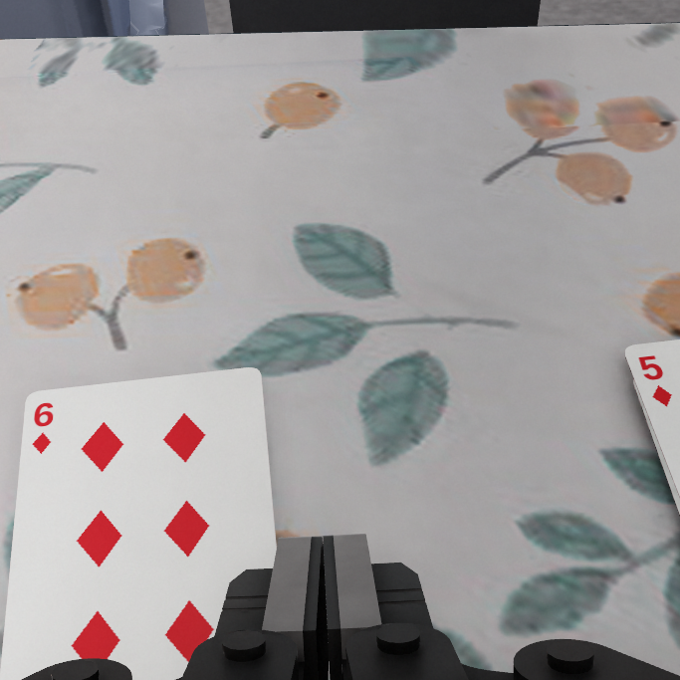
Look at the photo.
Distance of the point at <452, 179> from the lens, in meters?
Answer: 0.296 m
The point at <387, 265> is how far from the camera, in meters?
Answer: 0.275 m
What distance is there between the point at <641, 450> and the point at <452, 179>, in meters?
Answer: 0.101 m
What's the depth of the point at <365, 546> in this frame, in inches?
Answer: 5.9 in
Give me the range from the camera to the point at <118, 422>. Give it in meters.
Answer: 0.240 m
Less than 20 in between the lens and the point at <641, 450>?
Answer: yes
